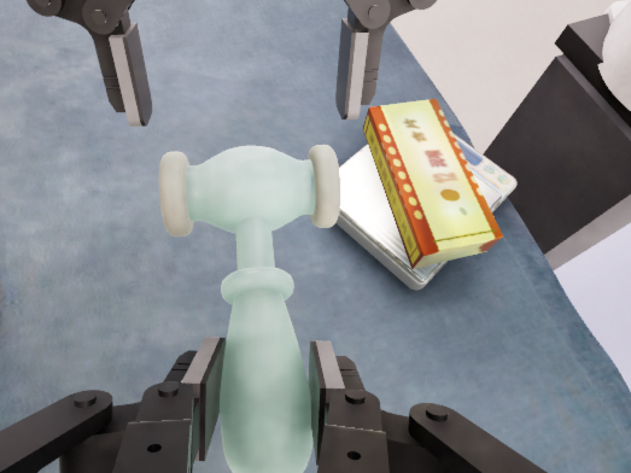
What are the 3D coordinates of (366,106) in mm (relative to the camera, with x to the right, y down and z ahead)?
(42, -111, 384)

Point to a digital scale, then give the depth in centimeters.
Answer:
(367, 205), 32.0 centimeters

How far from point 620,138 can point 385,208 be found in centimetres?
23.9

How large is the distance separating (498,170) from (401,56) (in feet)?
0.47

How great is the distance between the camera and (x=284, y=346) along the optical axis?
0.14 m

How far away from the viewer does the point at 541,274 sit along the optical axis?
1.089ft

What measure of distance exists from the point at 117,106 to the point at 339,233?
7.31 inches

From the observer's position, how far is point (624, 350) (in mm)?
732

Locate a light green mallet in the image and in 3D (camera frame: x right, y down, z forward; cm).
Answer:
(273, 199), at (-1.6, -1.4, 16.7)

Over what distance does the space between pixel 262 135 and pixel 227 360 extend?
9.80 inches

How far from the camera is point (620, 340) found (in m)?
0.74

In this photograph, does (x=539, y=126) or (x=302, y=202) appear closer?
(x=302, y=202)

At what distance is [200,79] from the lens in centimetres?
37.9

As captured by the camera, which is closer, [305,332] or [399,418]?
[399,418]

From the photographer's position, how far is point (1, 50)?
371 mm

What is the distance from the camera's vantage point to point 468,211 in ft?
0.98

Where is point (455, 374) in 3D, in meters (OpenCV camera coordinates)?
(0.088, 0.088, 0.293)

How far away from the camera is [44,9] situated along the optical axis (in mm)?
150

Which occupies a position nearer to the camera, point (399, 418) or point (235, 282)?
point (399, 418)
